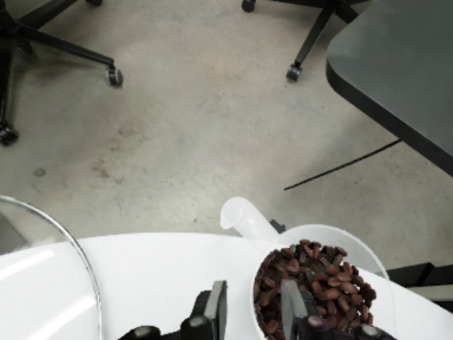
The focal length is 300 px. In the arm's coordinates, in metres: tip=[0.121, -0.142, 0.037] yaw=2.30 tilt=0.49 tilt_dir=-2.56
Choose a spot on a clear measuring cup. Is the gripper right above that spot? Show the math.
Clear measuring cup: at (267, 237)
Spot straight below the gripper: (250, 298)
Gap right in the image ≈ 0.007 m
Gap up in the image ≈ 0.032 m
Image right, in the arm's axes = (cos(yaw), sin(yaw)) = (cos(2.30), sin(2.30)) = (-0.666, 0.746)
Image up, in the arm's axes = (-sin(yaw), cos(yaw)) = (-0.746, -0.666)
Move = gap right × image right + gap up × image up = 0.007 × (-0.666, 0.746) + 0.032 × (-0.746, -0.666) = (-0.029, -0.016) m
Target = tip + move = (0.121, -0.142) + (-0.029, -0.016) = (0.092, -0.158) m
Length of the move = √((-0.029)² + (-0.016)²) = 0.033 m
Lined up (within 0.02 m)? 0.033 ≥ 0.02, so no
